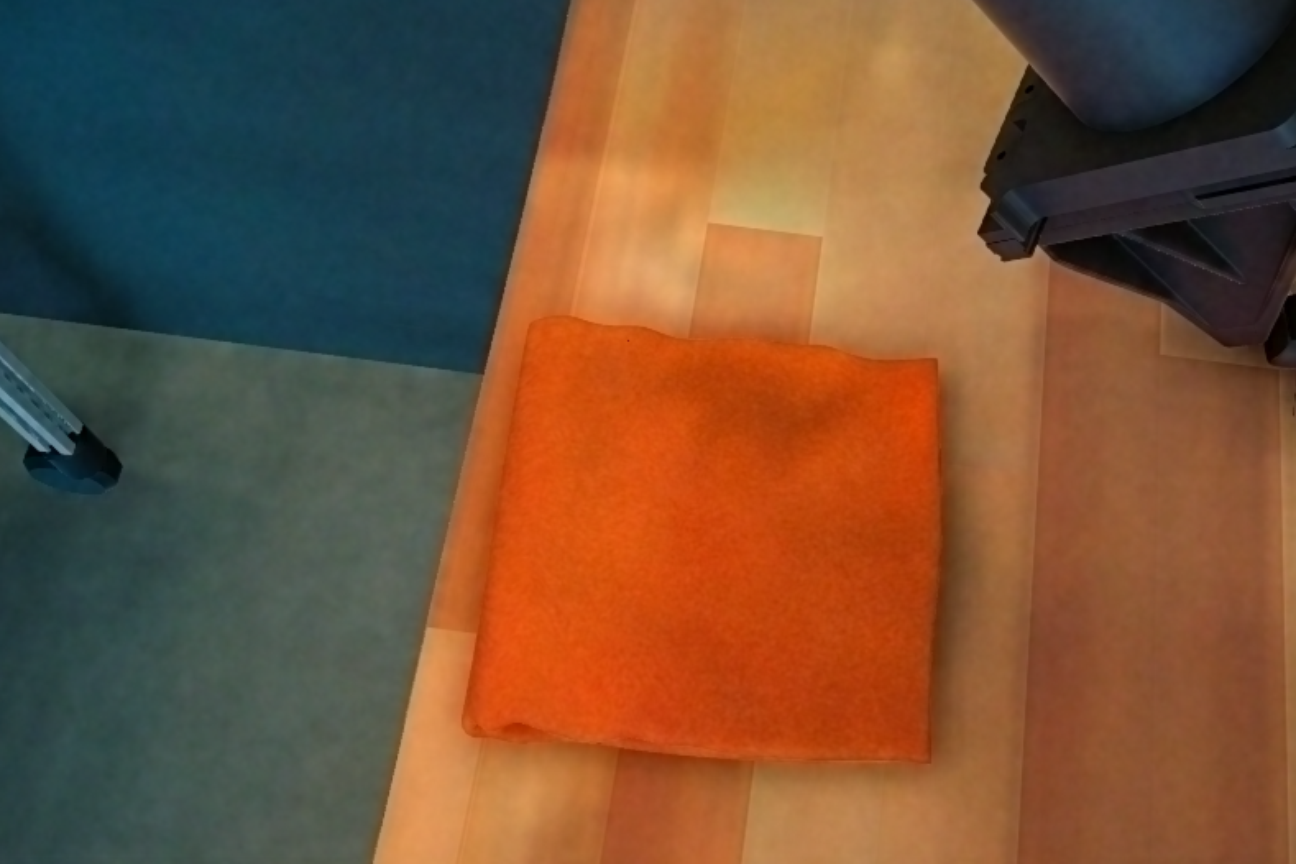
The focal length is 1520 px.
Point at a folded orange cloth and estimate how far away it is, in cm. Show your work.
Location: (730, 608)
Opposite edges: (492, 525), (940, 559)
Apparent size = sqrt((940 - 492)**2 + (559 - 525)**2) = 449 px
True size ~ 10.6 cm
Distance = focal length * true size / apparent size = 1520 * 10.6 / 449 = 35.9 cm
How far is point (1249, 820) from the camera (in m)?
0.345
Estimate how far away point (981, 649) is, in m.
0.360
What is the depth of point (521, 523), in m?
0.356
